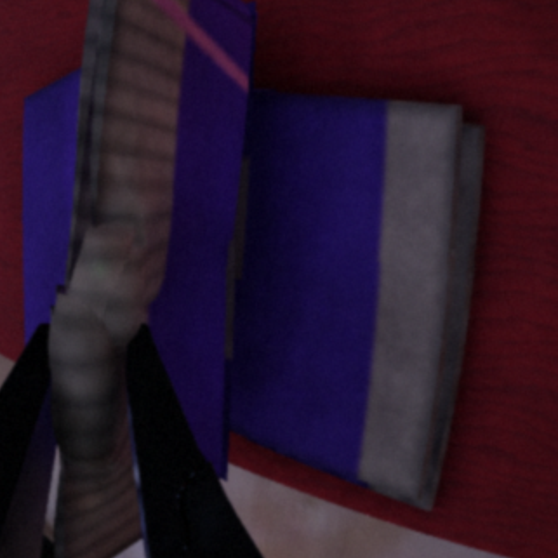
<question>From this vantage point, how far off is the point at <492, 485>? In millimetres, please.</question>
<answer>190 millimetres.</answer>
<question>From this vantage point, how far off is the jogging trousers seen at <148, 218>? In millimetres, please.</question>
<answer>135 millimetres.</answer>
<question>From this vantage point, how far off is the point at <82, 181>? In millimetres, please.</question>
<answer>127 millimetres.</answer>
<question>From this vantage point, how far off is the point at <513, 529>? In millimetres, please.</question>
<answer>187 millimetres.</answer>
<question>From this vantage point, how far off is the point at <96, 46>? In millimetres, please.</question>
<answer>128 millimetres.</answer>
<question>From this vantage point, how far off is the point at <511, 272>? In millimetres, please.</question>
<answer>178 millimetres.</answer>
